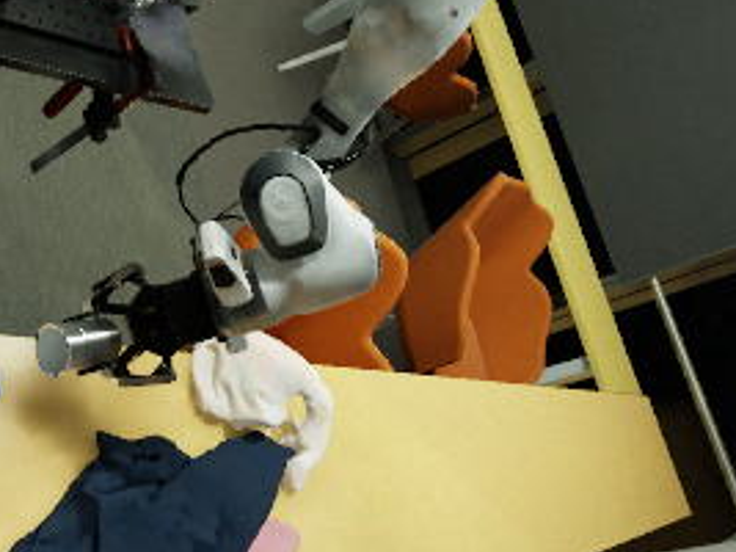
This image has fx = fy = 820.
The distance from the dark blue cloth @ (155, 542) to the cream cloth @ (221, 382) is 30.1 centimeters.
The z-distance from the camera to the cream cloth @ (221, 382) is 115.9 centimeters.
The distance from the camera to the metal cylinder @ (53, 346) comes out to 87.1 centimeters.
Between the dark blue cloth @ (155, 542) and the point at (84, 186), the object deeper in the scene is the point at (84, 186).
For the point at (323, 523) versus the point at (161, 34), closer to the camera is the point at (161, 34).
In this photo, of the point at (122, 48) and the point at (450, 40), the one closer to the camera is the point at (450, 40).
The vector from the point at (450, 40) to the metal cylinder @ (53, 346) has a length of 53.1 centimeters.
